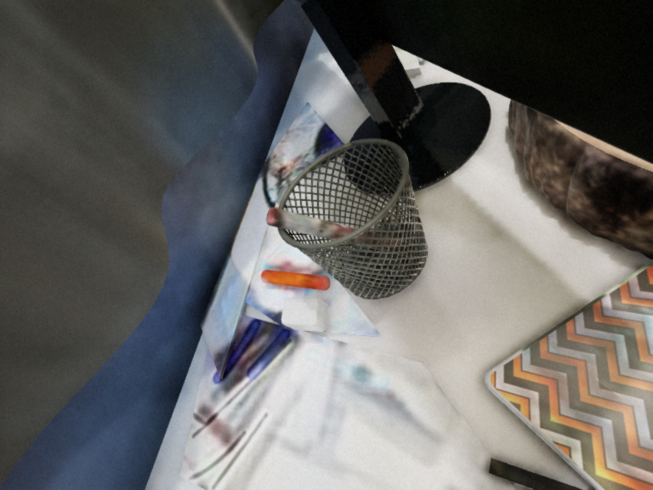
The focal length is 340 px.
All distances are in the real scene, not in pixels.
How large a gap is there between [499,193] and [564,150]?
0.072 m

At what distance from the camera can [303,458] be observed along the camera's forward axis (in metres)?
0.244

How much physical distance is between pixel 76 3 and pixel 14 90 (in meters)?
0.063

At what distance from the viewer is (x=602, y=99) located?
136mm

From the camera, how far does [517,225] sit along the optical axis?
0.269 metres

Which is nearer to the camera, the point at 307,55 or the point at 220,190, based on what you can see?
the point at 220,190

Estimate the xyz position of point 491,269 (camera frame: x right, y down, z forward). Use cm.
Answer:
(12.7, 1.9, 25.9)

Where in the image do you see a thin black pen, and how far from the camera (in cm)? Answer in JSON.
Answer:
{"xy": [495, 469], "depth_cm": 19.1}

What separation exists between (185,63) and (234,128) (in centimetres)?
21.3

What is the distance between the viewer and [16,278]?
0.464 feet

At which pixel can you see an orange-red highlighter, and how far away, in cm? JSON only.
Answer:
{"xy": [314, 282], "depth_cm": 30.9}

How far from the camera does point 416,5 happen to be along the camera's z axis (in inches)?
8.66

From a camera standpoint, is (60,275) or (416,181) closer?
(60,275)

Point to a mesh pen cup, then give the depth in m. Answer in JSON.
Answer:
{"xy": [400, 270], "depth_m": 0.259}

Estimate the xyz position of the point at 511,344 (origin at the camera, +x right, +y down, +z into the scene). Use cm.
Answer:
(12.5, 6.7, 22.7)

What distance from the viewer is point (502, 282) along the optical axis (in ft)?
0.822

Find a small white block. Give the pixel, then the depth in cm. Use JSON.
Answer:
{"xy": [301, 309], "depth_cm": 28.4}

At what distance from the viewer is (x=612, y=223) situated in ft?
0.722

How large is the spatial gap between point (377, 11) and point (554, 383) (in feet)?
0.981

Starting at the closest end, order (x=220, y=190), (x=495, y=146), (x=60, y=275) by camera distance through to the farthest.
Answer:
(x=60, y=275), (x=495, y=146), (x=220, y=190)

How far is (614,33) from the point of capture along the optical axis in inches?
4.61

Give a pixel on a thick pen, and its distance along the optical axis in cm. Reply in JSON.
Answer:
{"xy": [297, 222], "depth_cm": 23.6}
